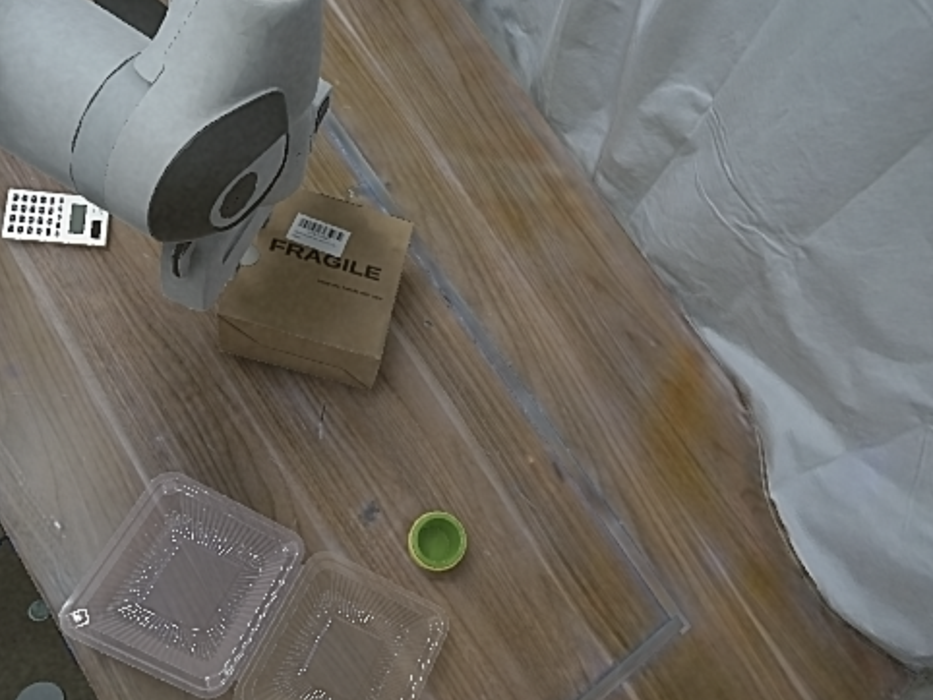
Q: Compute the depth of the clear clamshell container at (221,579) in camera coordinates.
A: It's roughly 639 millimetres from the lens.
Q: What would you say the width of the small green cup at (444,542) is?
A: I'd estimate 49 millimetres.
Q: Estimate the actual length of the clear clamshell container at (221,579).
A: About 289 millimetres.
